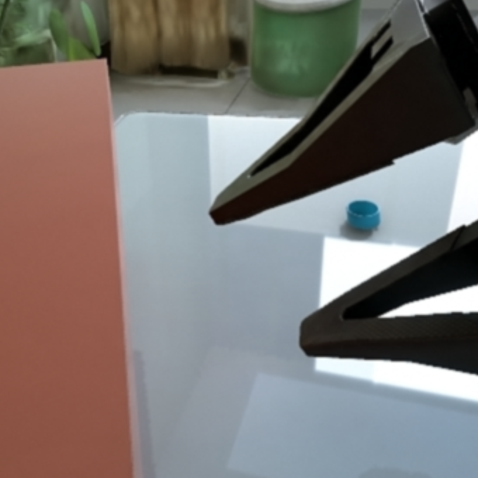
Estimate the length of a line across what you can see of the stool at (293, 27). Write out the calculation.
Real size: about 30.9 cm
Edge pixels: (251, 26), (358, 29)
Size in pixels = sqrt((358 - 251)^2 + (29 - 26)^2) = 107 px
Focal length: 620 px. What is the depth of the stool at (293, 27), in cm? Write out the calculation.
Depth = focal length * real size / size in pixels = 620 * 30.9 / 107 = 179.0 cm
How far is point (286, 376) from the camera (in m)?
0.281
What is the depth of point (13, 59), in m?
1.594
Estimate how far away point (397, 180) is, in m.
0.441
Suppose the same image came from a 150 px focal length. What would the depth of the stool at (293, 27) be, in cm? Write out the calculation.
Depth = focal length * real size / size in pixels = 150 * 30.9 / 107 = 43.3 cm
